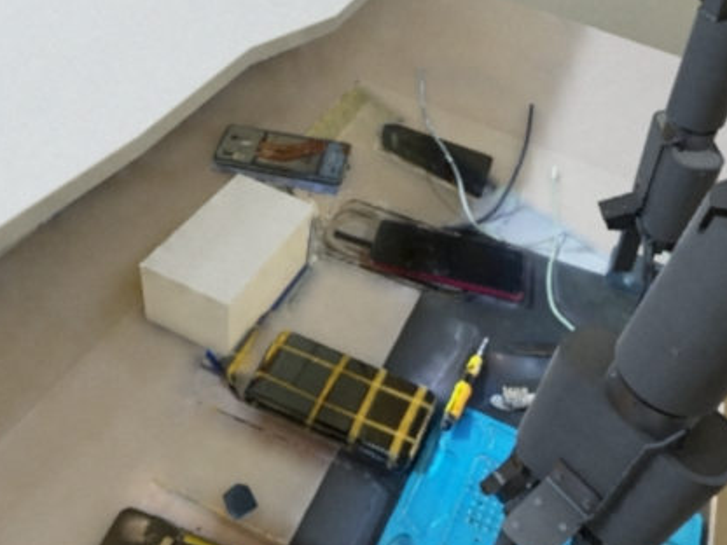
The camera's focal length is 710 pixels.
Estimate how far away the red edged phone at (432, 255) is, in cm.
76.6
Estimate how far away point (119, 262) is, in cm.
71.3
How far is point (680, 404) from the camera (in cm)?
28.4
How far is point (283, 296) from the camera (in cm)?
71.6
